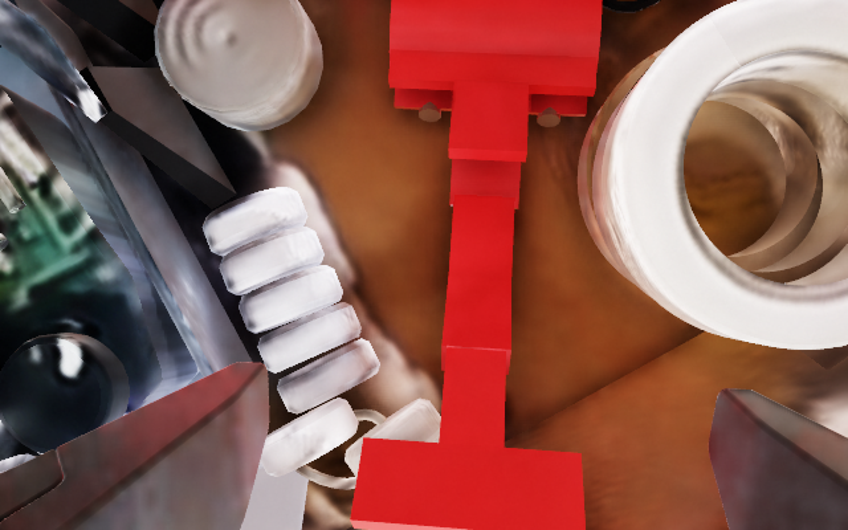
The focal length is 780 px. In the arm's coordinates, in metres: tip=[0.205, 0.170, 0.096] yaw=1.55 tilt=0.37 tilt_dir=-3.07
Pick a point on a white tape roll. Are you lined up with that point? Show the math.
White tape roll: pixel (794, 49)
Going straight down, the gripper lands at: (482, 356)
Offset right in the image ~ 0.062 m
Offset up in the image ~ 0.070 m
Image right, in the arm's axes = (cos(yaw), sin(yaw)) = (cos(1.55), sin(1.55)) = (0.021, 1.000)
Image up, in the arm's axes = (-sin(yaw), cos(yaw)) = (-1.000, 0.021)
Move = offset right * image right + offset up * image up = 0.062 * (0.021, 1.000) + 0.070 * (-1.000, 0.021) = (-0.069, 0.063) m
Target = tip + move = (0.205, 0.170) + (-0.069, 0.063) = (0.136, 0.233) m
Length of the move = sqrt((-0.069)**2 + 0.063**2) = 0.093 m
Lined up (within 0.02 m)? 0.093 >= 0.02, so no
